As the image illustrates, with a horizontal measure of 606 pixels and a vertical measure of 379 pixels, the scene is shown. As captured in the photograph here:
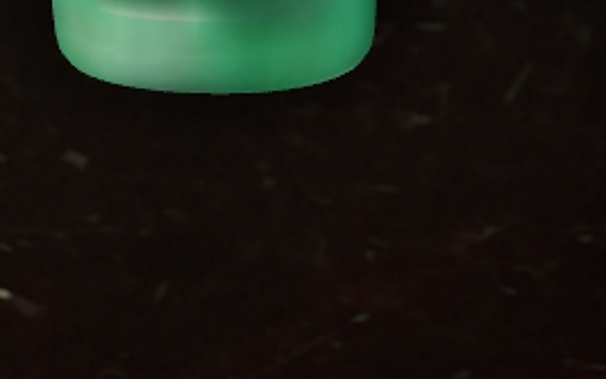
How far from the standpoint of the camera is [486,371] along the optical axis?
24.0 cm

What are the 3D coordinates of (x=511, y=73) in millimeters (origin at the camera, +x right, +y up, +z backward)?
(28, 16, -211)

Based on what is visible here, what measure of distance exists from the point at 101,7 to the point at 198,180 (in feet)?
0.15

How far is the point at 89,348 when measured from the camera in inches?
9.26

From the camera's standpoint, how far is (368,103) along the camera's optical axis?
0.21m

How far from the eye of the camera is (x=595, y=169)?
0.723 feet

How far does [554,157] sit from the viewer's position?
0.719 feet

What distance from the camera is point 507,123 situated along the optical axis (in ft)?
0.71

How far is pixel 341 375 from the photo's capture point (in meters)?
0.24

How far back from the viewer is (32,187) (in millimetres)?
219

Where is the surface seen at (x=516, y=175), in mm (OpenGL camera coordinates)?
(30, 2, -220)

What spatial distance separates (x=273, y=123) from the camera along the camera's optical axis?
21.4cm

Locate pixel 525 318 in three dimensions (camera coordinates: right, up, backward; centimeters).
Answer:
(3.3, -1.9, -23.5)
